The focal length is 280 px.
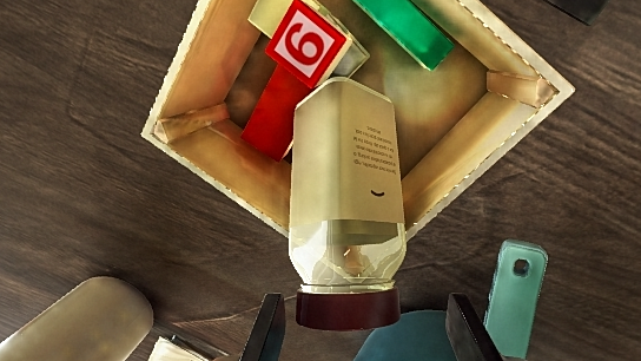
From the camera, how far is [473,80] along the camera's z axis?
14.3 cm

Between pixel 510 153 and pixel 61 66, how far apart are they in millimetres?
308

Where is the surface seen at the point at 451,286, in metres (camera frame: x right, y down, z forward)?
(0.105, 0.080, 0.212)

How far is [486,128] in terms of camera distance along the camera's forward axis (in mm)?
121

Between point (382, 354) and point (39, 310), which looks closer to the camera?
point (382, 354)

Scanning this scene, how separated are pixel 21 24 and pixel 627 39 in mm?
368

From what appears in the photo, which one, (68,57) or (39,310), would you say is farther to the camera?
(39,310)

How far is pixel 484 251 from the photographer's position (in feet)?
0.633

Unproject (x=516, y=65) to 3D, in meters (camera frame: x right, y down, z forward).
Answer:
(0.079, -0.046, 0.099)

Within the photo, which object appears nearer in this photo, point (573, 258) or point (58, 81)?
point (573, 258)

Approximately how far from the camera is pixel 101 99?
0.213 metres

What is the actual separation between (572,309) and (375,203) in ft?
0.672

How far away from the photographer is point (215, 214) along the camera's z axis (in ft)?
0.771

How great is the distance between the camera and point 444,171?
0.131 meters

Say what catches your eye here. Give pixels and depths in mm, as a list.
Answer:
- spice jar (329, 169): 113 mm
- tall cream container (87, 316): 256 mm
- green block (391, 6): 114 mm
- light teal utensil (522, 287): 128 mm
- number block (299, 43): 110 mm

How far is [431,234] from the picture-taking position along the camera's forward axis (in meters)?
0.197

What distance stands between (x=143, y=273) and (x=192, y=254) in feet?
0.206

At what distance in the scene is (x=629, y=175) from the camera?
148mm
